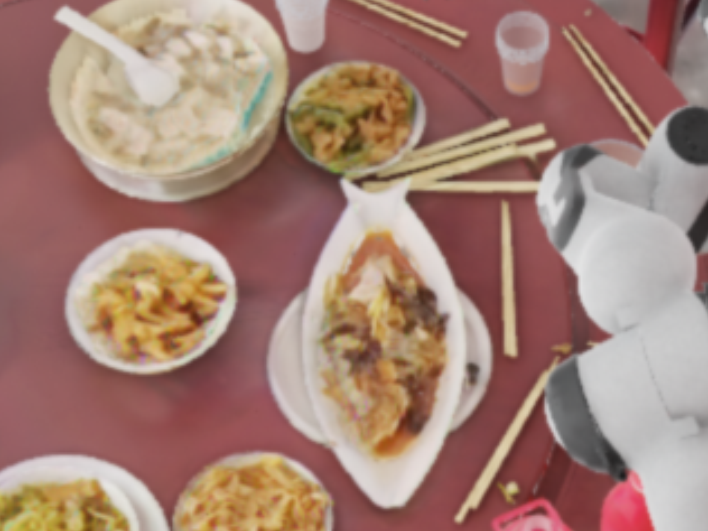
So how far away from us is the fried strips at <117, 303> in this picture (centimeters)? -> The fried strips at <117, 303> sits about 254 cm away.
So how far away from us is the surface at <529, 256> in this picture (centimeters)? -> The surface at <529, 256> sits about 264 cm away.
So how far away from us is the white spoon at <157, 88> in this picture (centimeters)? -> The white spoon at <157, 88> sits about 275 cm away.
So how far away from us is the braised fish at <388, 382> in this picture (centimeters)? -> The braised fish at <388, 382> sits about 250 cm away.
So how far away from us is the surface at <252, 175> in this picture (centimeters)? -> The surface at <252, 175> sits about 273 cm away.
